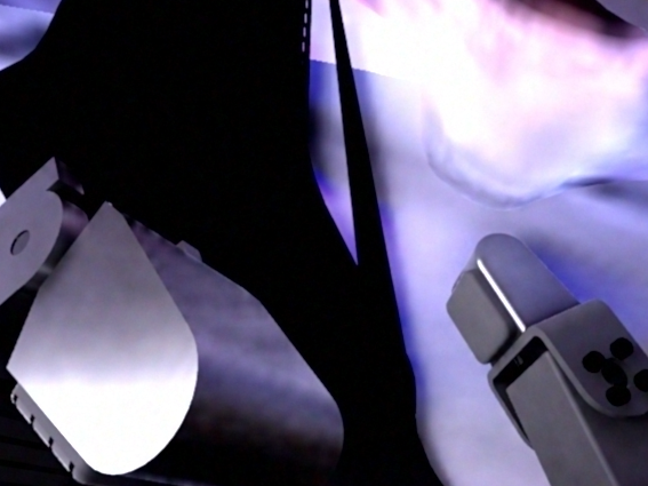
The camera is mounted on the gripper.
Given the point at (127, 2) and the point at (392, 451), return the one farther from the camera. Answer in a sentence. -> My answer is the point at (392, 451).
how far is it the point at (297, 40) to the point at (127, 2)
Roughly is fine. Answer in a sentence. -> It comes to 3cm.
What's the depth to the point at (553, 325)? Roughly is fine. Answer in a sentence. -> Its depth is about 12cm.
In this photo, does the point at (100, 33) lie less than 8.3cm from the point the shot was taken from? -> No.
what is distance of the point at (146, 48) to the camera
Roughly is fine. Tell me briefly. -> Approximately 12cm.
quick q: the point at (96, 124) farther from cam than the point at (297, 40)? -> Yes.
